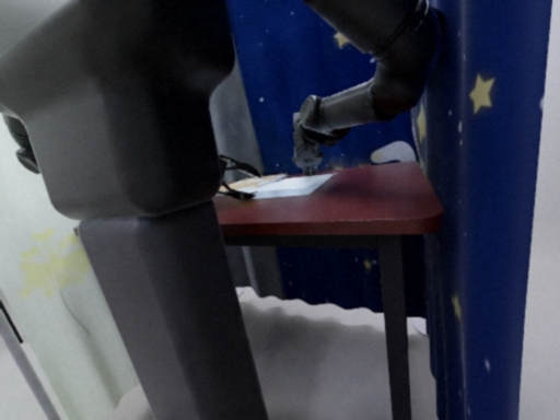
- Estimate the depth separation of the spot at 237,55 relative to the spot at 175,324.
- 0.675 meters.
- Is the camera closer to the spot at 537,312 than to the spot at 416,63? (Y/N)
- N.
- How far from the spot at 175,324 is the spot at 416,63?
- 0.466 meters.
